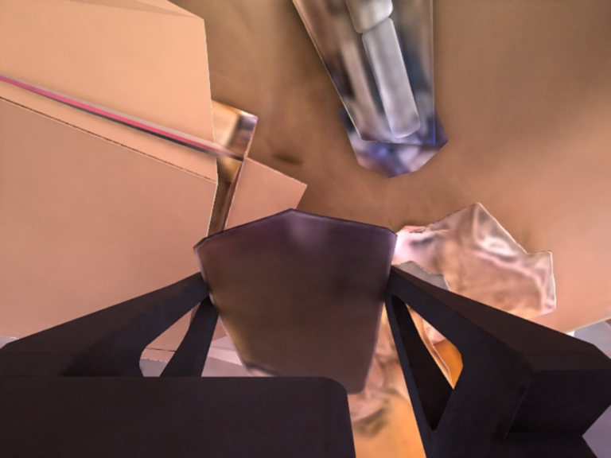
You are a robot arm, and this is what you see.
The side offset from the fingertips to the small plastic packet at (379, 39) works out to 52 millimeters right.
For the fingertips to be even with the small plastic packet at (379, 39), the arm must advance 113 millimeters.
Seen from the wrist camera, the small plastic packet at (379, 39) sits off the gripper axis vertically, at 114 millimeters up.
